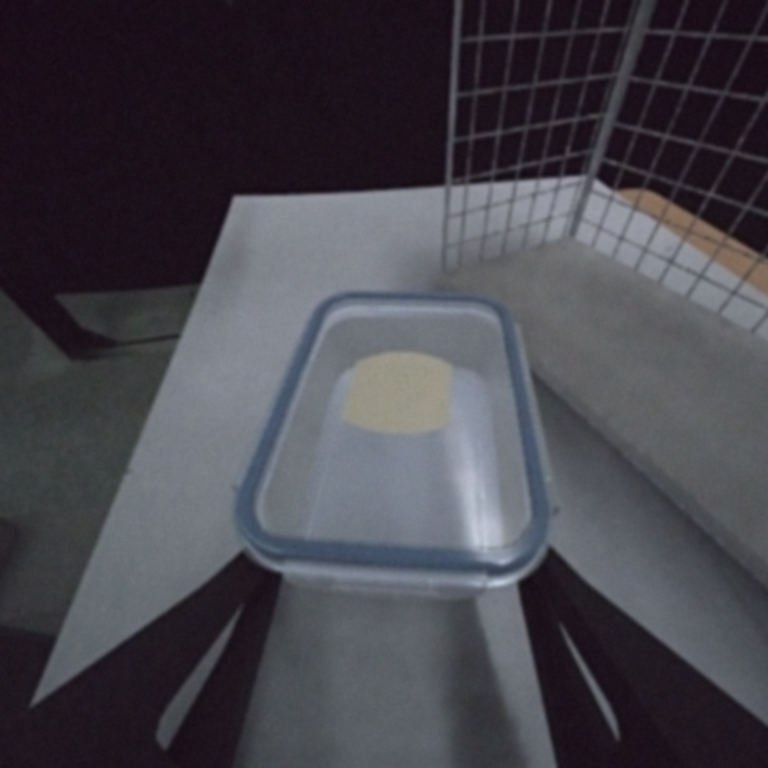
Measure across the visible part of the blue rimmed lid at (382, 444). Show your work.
True span ≈ 9.1 cm
Edge pixels: (251, 441), (546, 449)
Span in pixels = √((546 − 251)² + (449 − 441)²) = 295 px
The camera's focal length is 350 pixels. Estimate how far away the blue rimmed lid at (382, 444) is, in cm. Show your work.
Depth = focal length × true span / span in pixels = 350 × 9.1 / 295 = 10.8 cm
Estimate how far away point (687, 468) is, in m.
0.180
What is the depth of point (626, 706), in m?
0.062
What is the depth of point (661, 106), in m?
1.061
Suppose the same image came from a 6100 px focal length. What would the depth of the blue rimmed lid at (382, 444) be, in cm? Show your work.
Depth = focal length × true span / span in pixels = 6100 × 9.1 / 295 = 188.2 cm
